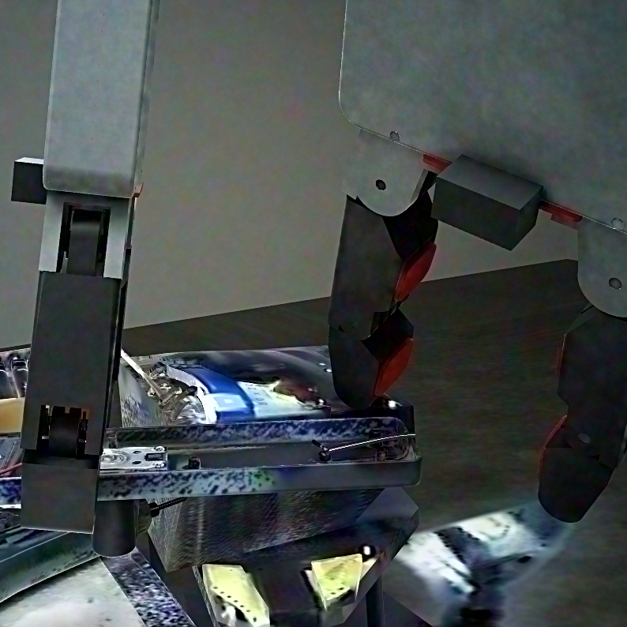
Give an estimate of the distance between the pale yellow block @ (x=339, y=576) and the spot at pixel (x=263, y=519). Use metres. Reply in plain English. A string stretched from the pale yellow block @ (x=339, y=576) to the spot at pixel (x=263, y=519) would measure 0.12 m.
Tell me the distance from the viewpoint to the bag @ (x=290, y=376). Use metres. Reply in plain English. In this image, the depth of the bag @ (x=290, y=376) is roughly 1.33 m.
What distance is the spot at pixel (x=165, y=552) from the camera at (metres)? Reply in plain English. The z-distance from the camera to the spot at pixel (x=165, y=552) is 1.41 m.
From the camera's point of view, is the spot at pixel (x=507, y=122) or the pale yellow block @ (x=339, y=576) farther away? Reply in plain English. Between the pale yellow block @ (x=339, y=576) and the spot at pixel (x=507, y=122), the greater distance from the camera belongs to the pale yellow block @ (x=339, y=576).
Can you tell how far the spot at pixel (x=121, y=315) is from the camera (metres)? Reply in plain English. The spot at pixel (x=121, y=315) has a depth from the camera of 0.68 m.
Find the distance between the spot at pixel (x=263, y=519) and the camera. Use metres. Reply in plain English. Along the camera's viewing axis, the spot at pixel (x=263, y=519) is 1.40 m out.
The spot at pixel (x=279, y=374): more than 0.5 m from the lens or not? Yep.
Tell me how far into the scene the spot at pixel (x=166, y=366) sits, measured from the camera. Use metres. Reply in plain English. The spot at pixel (x=166, y=366) has a depth from the camera of 1.57 m.
